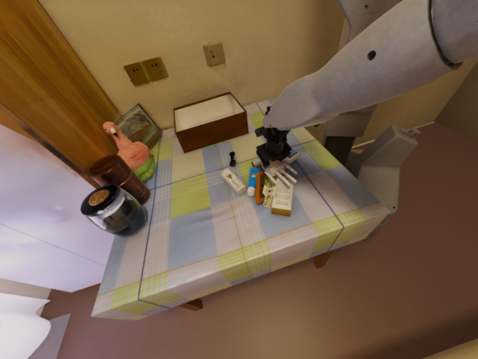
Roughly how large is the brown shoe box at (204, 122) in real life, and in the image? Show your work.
Physical size ~ 35.4 cm
Opposite edges: (174, 132), (245, 110)
Size in the image = sqrt((245 - 174)**2 + (132 - 110)**2) = 74 px
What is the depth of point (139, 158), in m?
0.729
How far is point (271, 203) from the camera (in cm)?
57.7
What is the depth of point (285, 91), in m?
0.374
